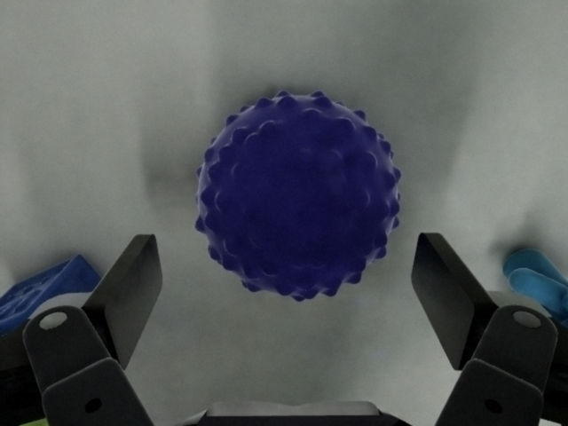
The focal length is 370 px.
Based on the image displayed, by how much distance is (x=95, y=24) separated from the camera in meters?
0.167

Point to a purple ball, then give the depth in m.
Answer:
(302,193), 0.117 m

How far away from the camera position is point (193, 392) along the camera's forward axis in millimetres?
280

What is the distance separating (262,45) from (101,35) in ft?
0.240

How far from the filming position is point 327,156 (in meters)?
0.117

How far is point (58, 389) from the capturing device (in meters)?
0.059

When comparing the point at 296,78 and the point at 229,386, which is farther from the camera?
the point at 229,386

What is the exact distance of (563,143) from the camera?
0.189 m

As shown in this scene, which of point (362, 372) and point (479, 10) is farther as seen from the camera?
point (362, 372)

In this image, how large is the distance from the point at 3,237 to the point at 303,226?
20.0 cm

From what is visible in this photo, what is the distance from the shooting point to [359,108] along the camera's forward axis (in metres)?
0.182

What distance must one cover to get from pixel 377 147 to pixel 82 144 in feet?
0.495

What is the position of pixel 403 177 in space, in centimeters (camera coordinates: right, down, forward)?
(6.4, -1.9, 19.9)

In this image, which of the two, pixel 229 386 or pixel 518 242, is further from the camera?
pixel 229 386

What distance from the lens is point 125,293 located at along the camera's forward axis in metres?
0.097

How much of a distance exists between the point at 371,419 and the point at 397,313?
191 millimetres

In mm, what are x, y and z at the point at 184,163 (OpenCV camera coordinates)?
(-53, -26, 197)

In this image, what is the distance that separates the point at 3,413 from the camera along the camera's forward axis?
7.6 centimetres
